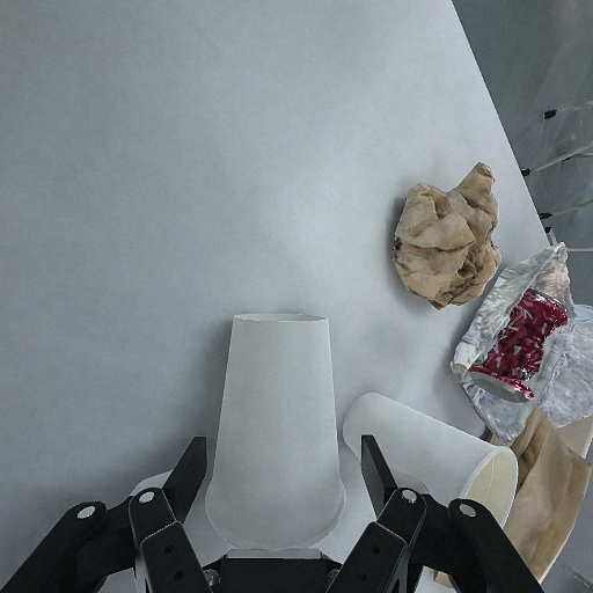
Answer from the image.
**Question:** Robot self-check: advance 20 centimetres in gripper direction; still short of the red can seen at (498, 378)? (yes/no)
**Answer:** no

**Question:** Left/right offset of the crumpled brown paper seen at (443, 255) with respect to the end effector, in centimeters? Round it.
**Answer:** 12 centimetres right

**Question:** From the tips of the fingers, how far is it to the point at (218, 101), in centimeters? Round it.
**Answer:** 20 centimetres

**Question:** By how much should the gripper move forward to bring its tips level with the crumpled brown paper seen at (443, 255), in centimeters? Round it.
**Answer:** 6 centimetres

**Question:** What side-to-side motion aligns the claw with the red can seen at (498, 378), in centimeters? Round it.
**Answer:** 22 centimetres right

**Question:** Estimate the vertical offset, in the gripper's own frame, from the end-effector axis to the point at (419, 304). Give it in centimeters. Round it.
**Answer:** 7 centimetres up

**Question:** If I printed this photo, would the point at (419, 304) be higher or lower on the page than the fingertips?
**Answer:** higher

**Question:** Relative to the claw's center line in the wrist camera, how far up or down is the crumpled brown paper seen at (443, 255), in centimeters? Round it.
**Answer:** 11 centimetres up

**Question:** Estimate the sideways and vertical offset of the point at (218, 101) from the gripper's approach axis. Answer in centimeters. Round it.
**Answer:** 4 centimetres left, then 19 centimetres up

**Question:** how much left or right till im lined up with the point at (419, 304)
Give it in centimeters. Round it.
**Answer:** 13 centimetres right

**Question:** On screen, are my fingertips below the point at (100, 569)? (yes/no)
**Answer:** no

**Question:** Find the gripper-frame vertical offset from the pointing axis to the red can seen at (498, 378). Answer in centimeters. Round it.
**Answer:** 1 centimetre down

